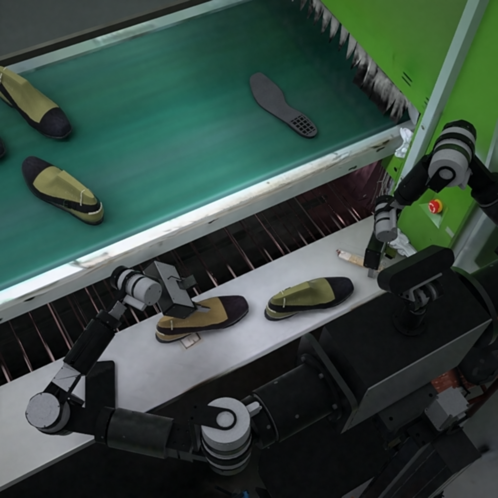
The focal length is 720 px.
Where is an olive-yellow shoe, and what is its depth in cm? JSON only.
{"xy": [24, 97], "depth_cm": 193.5}
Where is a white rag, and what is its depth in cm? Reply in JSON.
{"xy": [406, 136], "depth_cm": 202.6}
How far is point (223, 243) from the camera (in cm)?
250.0
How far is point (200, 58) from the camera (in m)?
2.16
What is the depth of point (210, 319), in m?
1.99
